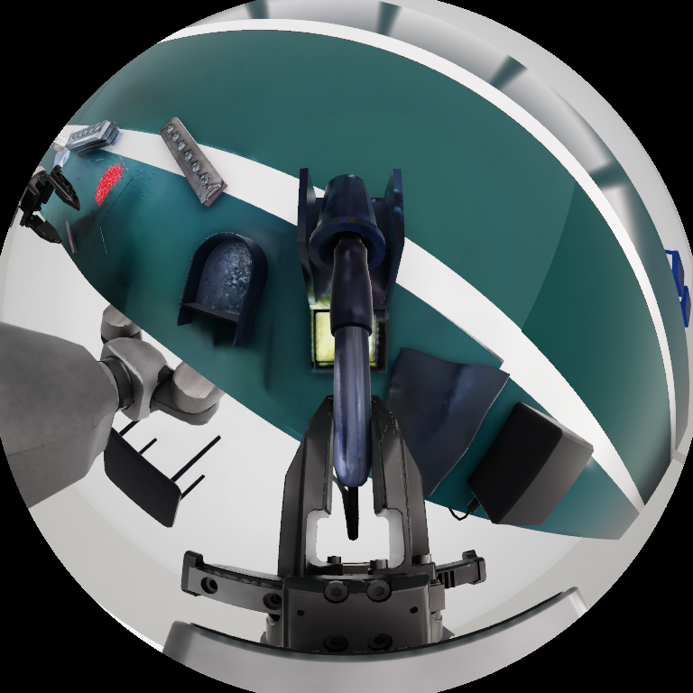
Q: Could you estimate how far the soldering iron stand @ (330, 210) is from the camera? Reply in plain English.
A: The range from the camera to the soldering iron stand @ (330, 210) is 13.1 centimeters.
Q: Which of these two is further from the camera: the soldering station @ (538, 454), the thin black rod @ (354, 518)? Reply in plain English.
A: Of the soldering station @ (538, 454) and the thin black rod @ (354, 518), the one with the larger depth is the soldering station.
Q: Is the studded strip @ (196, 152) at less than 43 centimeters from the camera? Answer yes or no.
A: Yes
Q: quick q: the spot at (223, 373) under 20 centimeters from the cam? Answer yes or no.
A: No
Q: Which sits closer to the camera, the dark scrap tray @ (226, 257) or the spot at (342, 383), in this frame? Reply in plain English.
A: In the depth comparison of the dark scrap tray @ (226, 257) and the spot at (342, 383), the closer one is the spot at (342, 383).
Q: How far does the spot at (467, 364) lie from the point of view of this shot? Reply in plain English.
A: The spot at (467, 364) sits 25.2 centimeters from the camera.
